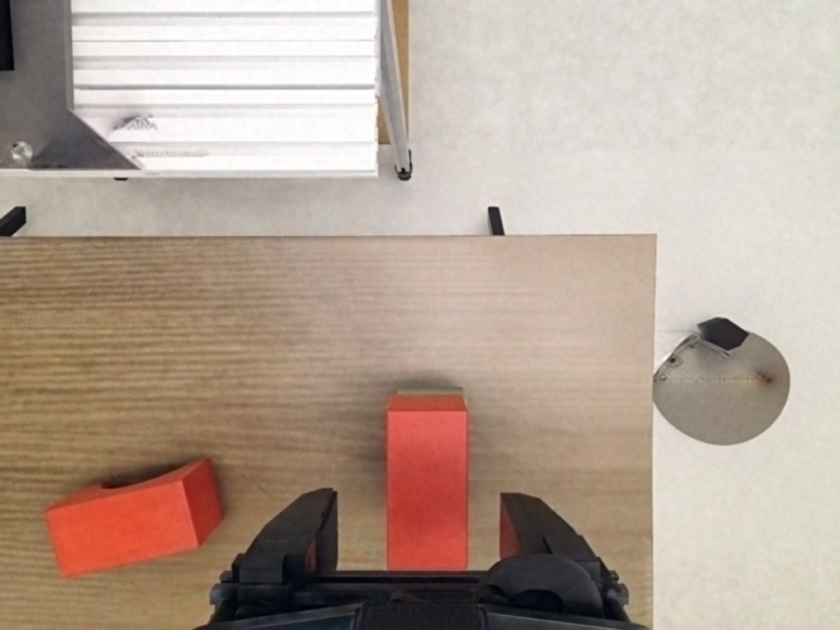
Of the spot at (342,442) and the red arch @ (152,517), the manipulator's fingertips sit nearer to the spot at (342,442).
Comparing distances from the fingertips to the spot at (70,161) and to the spot at (415,266), the shorter one belongs to the spot at (415,266).
